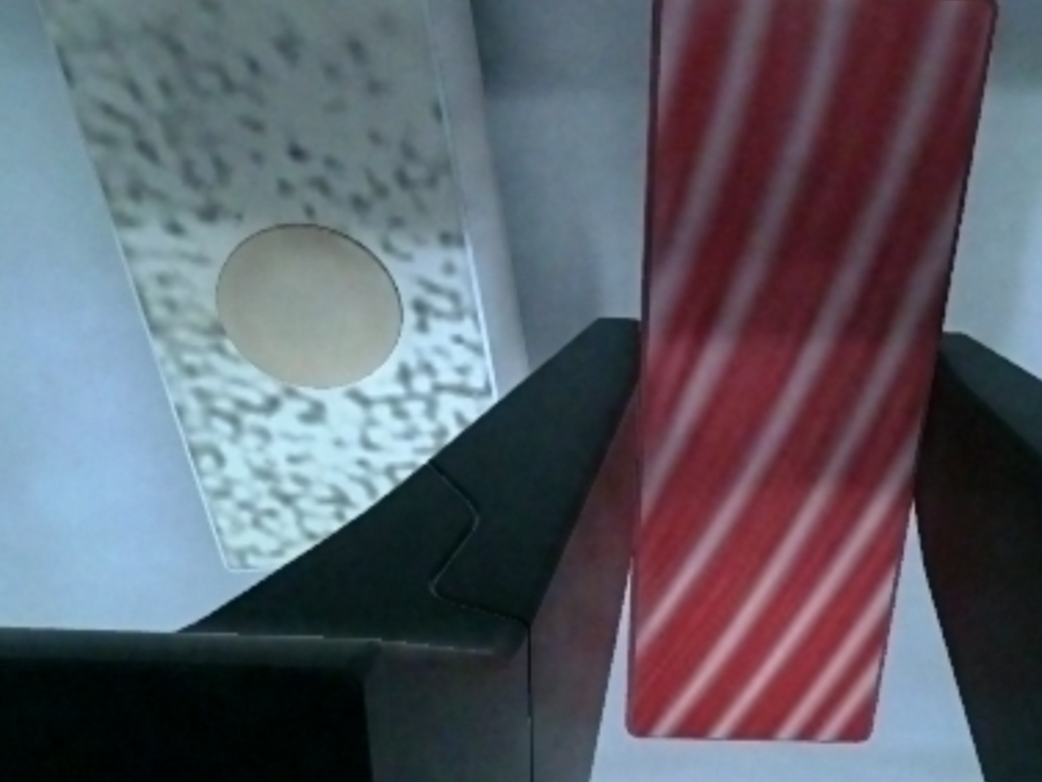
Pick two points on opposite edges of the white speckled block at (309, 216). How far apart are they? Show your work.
True size ≈ 4.0 cm
Opposite edges: (127, 277), (494, 155)
Apparent size = √((494 - 127)² + (277 - 155)²) = 387 px
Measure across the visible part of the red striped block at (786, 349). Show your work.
True size ≈ 2.5 cm
Opposite edges: (638, 343), (936, 356)
Apparent size = √((936 - 638)² + (356 - 343)²) = 298 px
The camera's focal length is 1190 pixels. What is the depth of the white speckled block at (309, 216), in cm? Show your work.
Depth = focal length · true size / apparent size = 1190 · 4.0 / 387 = 12.3 cm
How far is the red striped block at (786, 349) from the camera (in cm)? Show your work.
Depth = focal length · true size / apparent size = 1190 · 2.5 / 298 = 10.0 cm
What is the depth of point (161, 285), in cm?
12.4
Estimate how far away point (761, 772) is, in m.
0.193
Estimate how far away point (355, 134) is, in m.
0.117
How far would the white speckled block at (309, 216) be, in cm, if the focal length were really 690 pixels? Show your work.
Depth = focal length · true size / apparent size = 690 · 4.0 / 387 = 7.1 cm
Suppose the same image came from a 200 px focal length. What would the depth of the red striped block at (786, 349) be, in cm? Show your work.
Depth = focal length · true size / apparent size = 200 · 2.5 / 298 = 1.7 cm
